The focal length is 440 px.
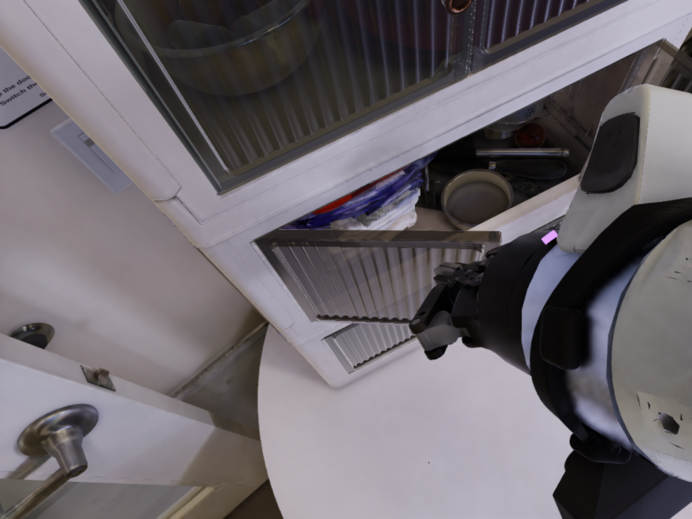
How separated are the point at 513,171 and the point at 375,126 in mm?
349

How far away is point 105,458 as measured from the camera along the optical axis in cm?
71.2

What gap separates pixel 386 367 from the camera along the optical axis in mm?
811

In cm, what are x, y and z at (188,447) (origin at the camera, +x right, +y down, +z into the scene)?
(-31.2, 37.2, 88.2)

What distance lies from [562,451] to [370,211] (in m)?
0.50

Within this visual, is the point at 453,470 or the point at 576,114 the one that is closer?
the point at 576,114

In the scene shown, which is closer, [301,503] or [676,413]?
[676,413]

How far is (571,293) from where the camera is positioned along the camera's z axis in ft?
0.47

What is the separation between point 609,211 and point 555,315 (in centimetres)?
4.2

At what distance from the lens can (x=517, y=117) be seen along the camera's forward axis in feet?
2.09

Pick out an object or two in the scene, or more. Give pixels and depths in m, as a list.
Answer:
- black utensil [550, 169]: 0.587 m

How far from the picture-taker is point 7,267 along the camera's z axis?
56.3cm

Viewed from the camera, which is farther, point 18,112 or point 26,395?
point 26,395

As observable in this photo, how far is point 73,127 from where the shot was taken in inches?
19.55

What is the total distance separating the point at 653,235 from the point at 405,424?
27.18 inches

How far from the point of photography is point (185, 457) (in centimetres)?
90.6

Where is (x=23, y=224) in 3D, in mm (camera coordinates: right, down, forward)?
(-391, -43, 539)

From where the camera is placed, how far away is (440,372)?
79.1 cm
